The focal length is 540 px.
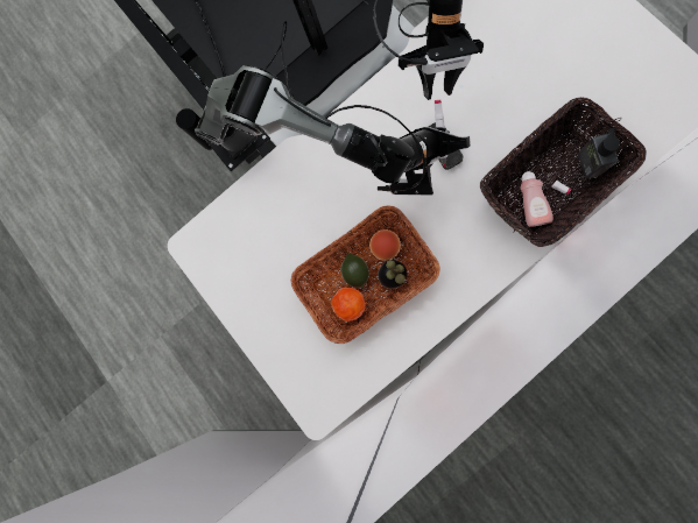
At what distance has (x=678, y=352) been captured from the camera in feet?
6.001

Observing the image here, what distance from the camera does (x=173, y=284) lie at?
2.105m

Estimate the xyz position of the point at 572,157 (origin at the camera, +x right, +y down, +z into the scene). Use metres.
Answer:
(0.497, -0.230, 1.212)

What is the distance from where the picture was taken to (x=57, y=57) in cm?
231.5

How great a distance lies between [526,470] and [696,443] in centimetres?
54.5

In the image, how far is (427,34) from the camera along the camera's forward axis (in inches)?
37.97

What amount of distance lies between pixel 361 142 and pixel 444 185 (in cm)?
41.8

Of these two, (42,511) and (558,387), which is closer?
(42,511)

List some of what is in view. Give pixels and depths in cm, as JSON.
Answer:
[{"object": "orange tangerine", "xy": [343, 308], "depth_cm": 116.5}, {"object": "green lemon-shaped fruit", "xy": [350, 273], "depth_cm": 117.5}, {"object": "dark brown wicker basket", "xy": [550, 134], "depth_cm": 118.0}, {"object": "pink bottle", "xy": [533, 196], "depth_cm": 117.6}, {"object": "dark pump bottle", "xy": [599, 156], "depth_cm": 109.9}]

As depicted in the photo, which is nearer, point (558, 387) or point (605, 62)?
point (605, 62)

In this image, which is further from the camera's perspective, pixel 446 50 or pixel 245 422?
pixel 245 422

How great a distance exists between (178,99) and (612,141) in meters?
1.725

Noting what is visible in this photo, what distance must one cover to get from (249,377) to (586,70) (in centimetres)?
148.2

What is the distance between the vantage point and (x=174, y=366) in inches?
81.15

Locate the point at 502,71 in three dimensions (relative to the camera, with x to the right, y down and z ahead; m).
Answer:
(0.358, -0.443, 1.267)

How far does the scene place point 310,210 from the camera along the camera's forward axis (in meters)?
1.287

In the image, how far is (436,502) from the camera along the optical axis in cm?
187.0

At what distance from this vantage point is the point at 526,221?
1.202m
